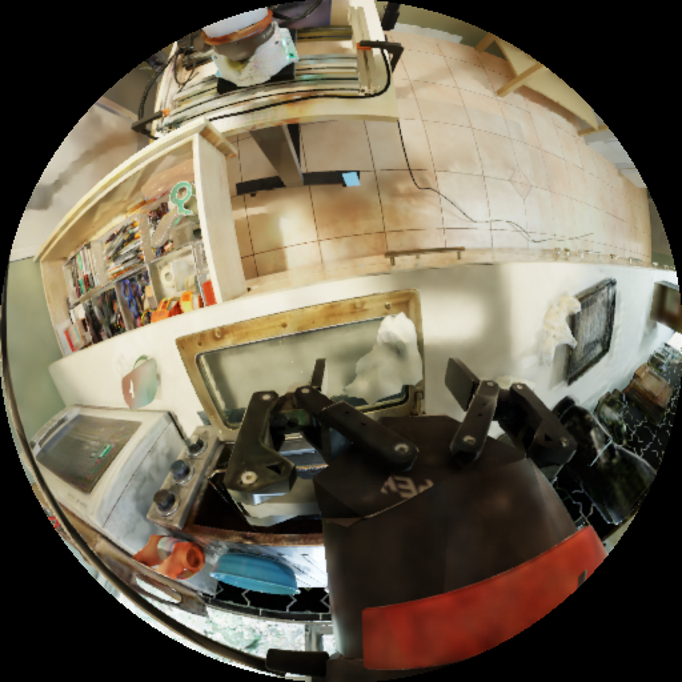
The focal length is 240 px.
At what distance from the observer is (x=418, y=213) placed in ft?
3.679

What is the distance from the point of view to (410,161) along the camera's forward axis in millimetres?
1006

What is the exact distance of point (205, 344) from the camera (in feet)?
0.948

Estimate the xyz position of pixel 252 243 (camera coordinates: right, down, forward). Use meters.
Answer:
(-0.476, -0.526, 1.133)

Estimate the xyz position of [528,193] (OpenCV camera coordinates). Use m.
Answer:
(1.309, -1.029, 1.049)

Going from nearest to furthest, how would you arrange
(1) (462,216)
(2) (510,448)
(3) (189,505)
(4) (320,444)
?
(2) (510,448) → (4) (320,444) → (3) (189,505) → (1) (462,216)

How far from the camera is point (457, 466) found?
0.067m

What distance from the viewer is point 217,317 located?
341mm

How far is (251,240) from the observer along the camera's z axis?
44.35 inches

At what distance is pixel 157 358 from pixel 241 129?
0.532m

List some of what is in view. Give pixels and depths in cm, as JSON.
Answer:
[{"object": "crumpled white paper towel", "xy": [386, 369], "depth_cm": 28.1}, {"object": "orange-red tape dispenser", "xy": [191, 561], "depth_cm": 16.7}, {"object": "dark rectangular panel", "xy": [598, 337], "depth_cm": 39.1}, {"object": "open wooden drawer", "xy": [208, 191], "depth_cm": 34.6}]

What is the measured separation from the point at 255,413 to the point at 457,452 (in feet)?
0.268

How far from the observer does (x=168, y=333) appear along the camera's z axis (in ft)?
1.128

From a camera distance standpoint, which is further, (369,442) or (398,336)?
(398,336)

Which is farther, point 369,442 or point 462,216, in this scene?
point 462,216

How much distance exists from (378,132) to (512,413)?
4.780ft

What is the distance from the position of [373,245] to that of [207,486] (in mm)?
1226

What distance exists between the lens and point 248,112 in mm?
319
